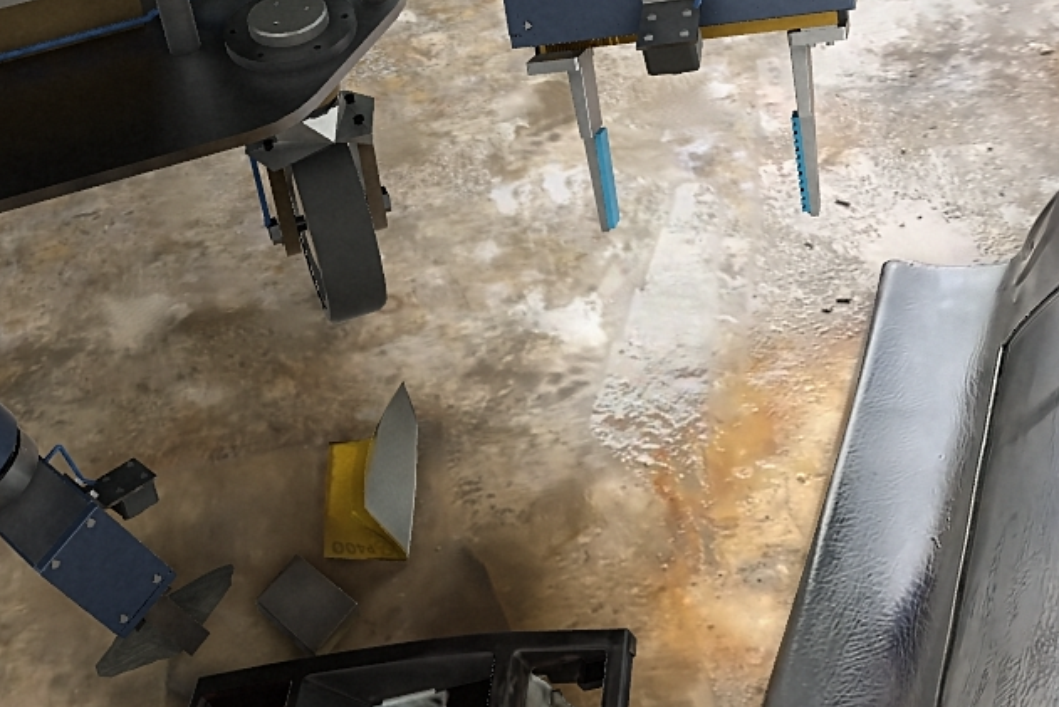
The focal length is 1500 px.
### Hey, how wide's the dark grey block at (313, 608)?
44 mm

